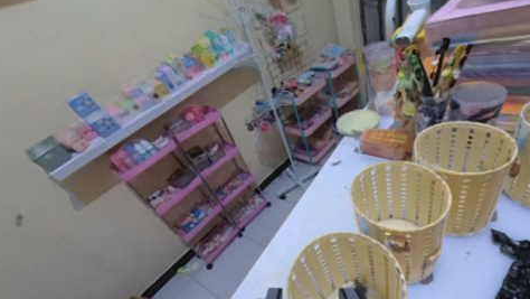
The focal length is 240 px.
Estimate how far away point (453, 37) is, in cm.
31.3
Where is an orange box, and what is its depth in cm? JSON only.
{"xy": [393, 149], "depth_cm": 36.9}
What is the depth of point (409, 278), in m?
0.237
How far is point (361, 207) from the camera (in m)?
0.268
